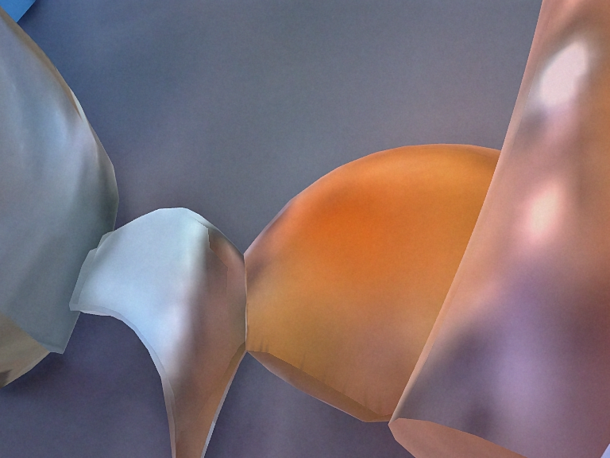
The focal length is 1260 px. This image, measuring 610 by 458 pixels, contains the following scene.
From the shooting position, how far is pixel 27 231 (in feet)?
1.458

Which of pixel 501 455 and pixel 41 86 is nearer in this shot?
pixel 501 455

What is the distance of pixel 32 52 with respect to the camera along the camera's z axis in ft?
1.506

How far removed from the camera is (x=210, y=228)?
0.483 metres

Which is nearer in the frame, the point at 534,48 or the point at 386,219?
the point at 534,48

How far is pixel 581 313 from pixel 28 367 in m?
0.322

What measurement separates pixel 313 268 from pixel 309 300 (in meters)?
0.012

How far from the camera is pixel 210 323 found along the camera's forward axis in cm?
46.5

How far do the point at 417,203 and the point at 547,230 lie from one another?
0.132m

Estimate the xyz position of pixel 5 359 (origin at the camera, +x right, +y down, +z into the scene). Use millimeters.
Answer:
(-118, 51, 495)

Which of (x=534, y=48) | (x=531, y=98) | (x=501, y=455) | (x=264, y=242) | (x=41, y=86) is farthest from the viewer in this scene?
(x=41, y=86)

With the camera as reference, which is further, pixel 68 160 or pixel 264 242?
pixel 68 160

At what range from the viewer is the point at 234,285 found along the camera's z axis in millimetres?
475

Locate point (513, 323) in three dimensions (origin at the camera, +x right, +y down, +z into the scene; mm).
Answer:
(43, 19, 259)

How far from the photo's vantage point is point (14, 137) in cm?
42.4

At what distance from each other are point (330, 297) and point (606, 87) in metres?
0.133

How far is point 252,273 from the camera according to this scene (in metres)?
0.417

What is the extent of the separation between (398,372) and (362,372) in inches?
0.43

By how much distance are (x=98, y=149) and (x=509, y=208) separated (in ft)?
0.874

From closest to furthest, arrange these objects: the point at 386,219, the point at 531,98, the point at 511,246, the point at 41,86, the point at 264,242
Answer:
the point at 511,246, the point at 531,98, the point at 386,219, the point at 264,242, the point at 41,86

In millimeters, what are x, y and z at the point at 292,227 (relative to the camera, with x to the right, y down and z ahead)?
(-4, -1, 418)

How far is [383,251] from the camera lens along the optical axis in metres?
0.392

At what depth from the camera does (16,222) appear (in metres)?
0.434
